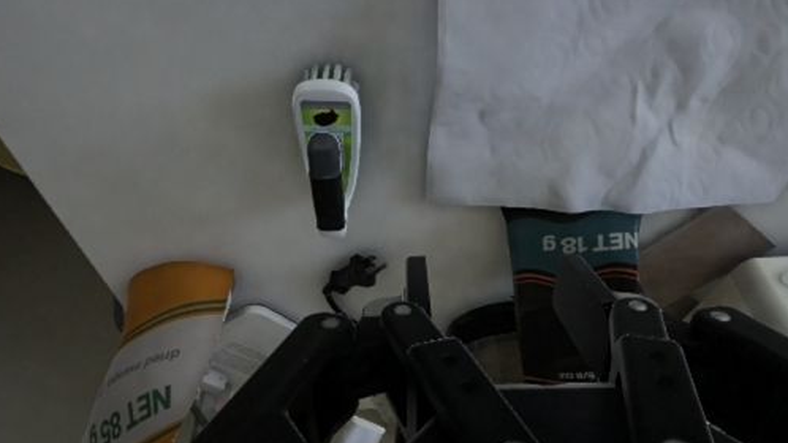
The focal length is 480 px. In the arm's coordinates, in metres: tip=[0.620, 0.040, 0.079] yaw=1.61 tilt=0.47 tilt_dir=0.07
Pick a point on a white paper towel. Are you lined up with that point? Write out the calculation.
White paper towel: at (628, 81)
Where the gripper would land: (452, 66)
Offset right in the picture ≈ 0.116 m
Offset up in the picture ≈ -0.029 m
Picture right, in the arm's axes = (cos(yaw), sin(yaw)) = (cos(1.61), sin(1.61)) = (-0.039, 0.999)
Picture up, in the arm's axes = (-sin(yaw), cos(yaw)) = (-0.999, -0.039)
Move = offset right * picture right + offset up * picture up = 0.116 * (-0.039, 0.999) + (-0.029) * (-0.999, -0.039) = (0.024, 0.117) m
Target = tip + move = (0.620, 0.040) + (0.024, 0.117) = (0.644, 0.157) m
Distance to move = sqrt(0.024^2 + 0.117^2) = 0.119 m
Lined up (within 0.02 m)? 0.119 >= 0.02, so no
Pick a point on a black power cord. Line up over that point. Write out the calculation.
Black power cord: at (363, 277)
Where the gripper would land: (452, 66)
Offset right in the picture ≈ -0.065 m
Offset up in the picture ≈ -0.199 m
Picture right, in the arm's axes = (cos(yaw), sin(yaw)) = (cos(1.61), sin(1.61)) = (-0.039, 0.999)
Picture up, in the arm's axes = (-sin(yaw), cos(yaw)) = (-0.999, -0.039)
Move = offset right * picture right + offset up * picture up = -0.065 * (-0.039, 0.999) + (-0.199) * (-0.999, -0.039) = (0.201, -0.057) m
Target = tip + move = (0.620, 0.040) + (0.201, -0.057) = (0.821, -0.017) m
Distance to move = sqrt(0.201^2 + (-0.057)^2) = 0.209 m
Lined up to begin with (within 0.02 m)? 0.209 >= 0.02, so no
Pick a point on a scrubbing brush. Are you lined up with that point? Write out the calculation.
Scrubbing brush: at (331, 174)
Where the gripper would land: (452, 66)
Offset right in the picture ≈ -0.070 m
Offset up in the picture ≈ -0.042 m
Picture right, in the arm's axes = (cos(yaw), sin(yaw)) = (cos(1.61), sin(1.61)) = (-0.039, 0.999)
Picture up, in the arm's axes = (-sin(yaw), cos(yaw)) = (-0.999, -0.039)
Move = offset right * picture right + offset up * picture up = -0.070 * (-0.039, 0.999) + (-0.042) * (-0.999, -0.039) = (0.045, -0.068) m
Target = tip + move = (0.620, 0.040) + (0.045, -0.068) = (0.665, -0.028) m
Distance to move = sqrt(0.045^2 + (-0.068)^2) = 0.082 m
Lined up (within 0.02 m)? 0.082 >= 0.02, so no
